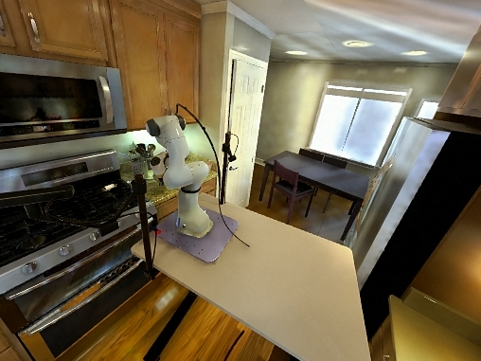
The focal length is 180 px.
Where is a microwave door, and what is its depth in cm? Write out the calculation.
Position in the image: (38, 103)
Opposite edges: (26, 56), (26, 139)
Size in pixels = 139 − 56 = 83 px
True size ≈ 39.8 cm
Depth = focal length × true size ÷ size in pixels = 180 × 39.8 ÷ 83 = 86.3 cm
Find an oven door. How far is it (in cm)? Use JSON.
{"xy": [114, 252], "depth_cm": 115.5}
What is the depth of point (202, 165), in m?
0.981
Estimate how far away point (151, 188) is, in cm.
154.0
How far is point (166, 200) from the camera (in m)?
1.450
